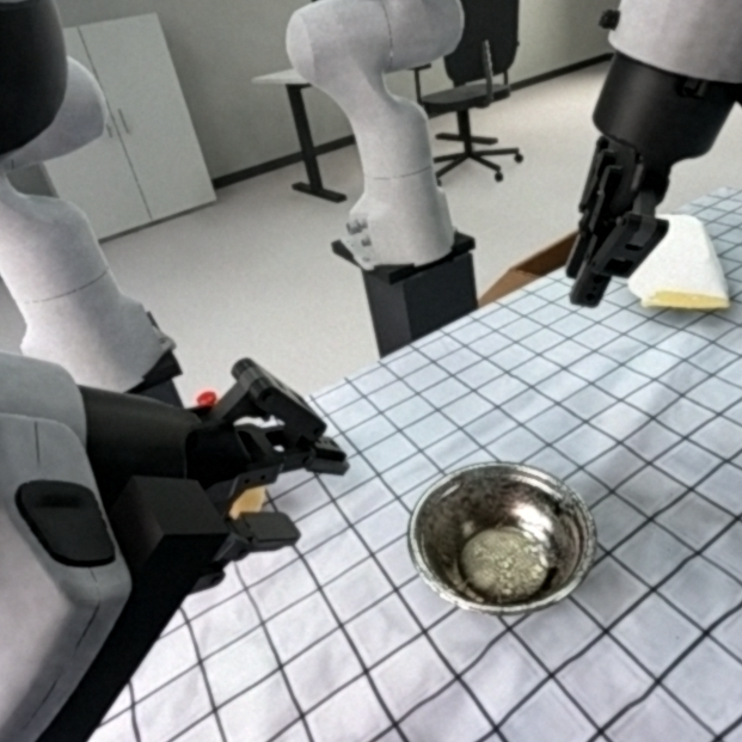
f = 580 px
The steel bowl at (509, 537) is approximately 13.2 cm in width.
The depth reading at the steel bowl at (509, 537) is 45.5 cm.
